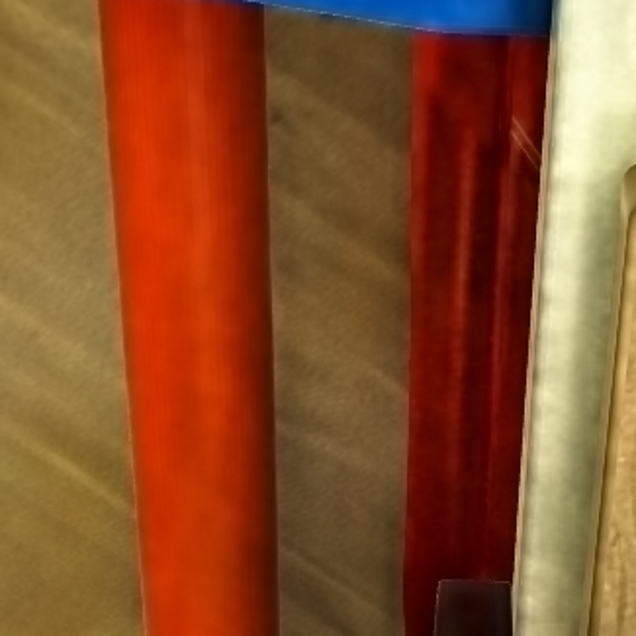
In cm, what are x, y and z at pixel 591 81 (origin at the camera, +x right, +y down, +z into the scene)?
(2.4, -2.0, 14.6)

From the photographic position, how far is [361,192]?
29.1 cm

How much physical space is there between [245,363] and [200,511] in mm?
24

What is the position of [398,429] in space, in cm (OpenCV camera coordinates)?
(1.5, 2.1, 31.6)

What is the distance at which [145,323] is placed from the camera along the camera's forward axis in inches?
8.91

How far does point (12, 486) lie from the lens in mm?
331

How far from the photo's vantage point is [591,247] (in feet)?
0.51

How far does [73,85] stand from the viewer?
0.28m

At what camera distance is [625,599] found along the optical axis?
16.4 cm

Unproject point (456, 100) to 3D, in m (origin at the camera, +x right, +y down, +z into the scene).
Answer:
(0.022, -0.034, 0.268)

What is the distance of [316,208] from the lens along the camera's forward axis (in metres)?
0.29

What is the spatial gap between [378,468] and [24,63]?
0.10 m

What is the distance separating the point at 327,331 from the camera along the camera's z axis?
0.31m

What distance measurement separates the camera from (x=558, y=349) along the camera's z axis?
161 mm
